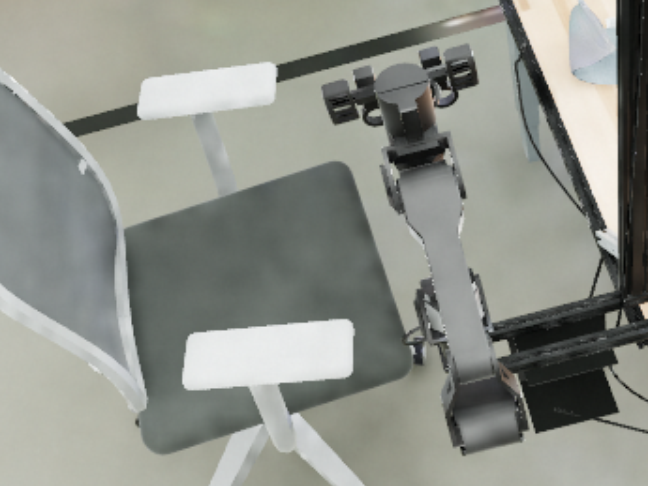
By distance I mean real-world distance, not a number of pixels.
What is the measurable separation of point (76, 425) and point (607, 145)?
1482mm

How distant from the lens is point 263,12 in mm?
3305

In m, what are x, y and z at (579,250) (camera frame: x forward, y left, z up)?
(2.575, -0.599, -0.017)

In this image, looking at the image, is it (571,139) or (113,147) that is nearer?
(571,139)

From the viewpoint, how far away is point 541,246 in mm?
2604

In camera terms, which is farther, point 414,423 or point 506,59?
point 506,59

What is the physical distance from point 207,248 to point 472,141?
995 millimetres

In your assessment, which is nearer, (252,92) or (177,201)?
(252,92)

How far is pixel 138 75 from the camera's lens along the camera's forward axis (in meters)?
3.26

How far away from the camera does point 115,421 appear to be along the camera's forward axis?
258.3 centimetres

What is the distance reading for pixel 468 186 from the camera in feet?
9.04

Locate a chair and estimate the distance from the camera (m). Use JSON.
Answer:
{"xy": [192, 310], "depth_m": 2.019}

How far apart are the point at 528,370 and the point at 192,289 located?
75.3cm

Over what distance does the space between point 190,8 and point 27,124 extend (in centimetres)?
162.8

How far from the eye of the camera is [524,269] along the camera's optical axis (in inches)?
101.50

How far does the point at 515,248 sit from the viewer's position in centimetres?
261.7

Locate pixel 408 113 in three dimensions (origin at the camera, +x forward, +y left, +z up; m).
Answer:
(1.119, -0.086, 0.132)

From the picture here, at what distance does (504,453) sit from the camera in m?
2.33
